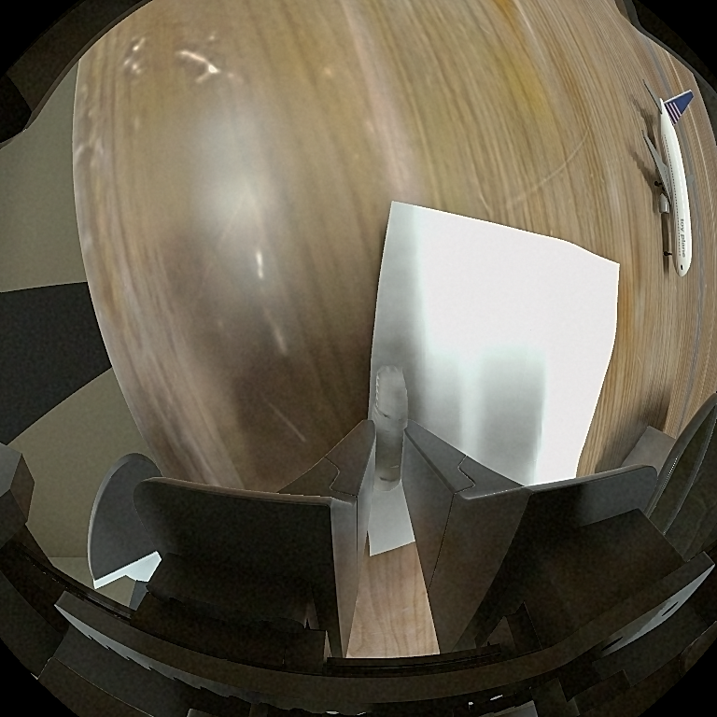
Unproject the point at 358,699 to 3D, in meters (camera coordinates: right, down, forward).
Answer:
(0.000, 0.033, 0.017)

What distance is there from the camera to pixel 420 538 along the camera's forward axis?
72 mm

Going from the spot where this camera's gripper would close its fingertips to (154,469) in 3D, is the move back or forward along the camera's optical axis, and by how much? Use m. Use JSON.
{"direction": "forward", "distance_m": 0.223}

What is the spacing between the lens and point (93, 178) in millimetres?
66

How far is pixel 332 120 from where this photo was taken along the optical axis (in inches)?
3.24

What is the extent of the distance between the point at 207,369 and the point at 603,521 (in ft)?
0.354

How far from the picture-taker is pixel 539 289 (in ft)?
0.386

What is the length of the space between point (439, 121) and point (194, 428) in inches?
5.59

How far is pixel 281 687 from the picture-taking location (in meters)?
0.018

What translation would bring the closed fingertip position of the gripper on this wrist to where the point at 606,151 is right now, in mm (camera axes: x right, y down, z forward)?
(134, -145, 5)

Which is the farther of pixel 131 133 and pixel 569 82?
pixel 569 82

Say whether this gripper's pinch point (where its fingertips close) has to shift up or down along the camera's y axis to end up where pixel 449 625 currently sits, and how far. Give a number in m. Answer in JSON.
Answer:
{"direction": "down", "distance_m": 0.031}

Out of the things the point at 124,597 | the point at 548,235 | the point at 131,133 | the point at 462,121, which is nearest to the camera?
the point at 131,133

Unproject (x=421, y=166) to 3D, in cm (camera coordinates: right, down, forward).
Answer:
(2.2, -6.7, 9.4)

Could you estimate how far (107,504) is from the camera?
1.104 ft

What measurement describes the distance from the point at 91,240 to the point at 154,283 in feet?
0.099

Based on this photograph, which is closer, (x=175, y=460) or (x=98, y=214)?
(x=98, y=214)

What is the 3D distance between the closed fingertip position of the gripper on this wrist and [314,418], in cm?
2.5

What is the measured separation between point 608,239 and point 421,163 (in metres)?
0.119

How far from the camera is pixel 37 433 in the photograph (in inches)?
30.46

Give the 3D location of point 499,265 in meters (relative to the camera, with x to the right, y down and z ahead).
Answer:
(0.054, -0.036, 0.109)

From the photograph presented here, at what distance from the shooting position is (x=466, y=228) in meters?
0.099

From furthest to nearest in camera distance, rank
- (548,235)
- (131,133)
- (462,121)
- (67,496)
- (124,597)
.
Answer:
(67,496)
(124,597)
(548,235)
(462,121)
(131,133)

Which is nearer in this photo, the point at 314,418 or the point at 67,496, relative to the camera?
the point at 314,418

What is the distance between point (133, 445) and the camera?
2.980 feet

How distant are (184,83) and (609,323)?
0.726ft

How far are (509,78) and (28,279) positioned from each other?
1379 mm
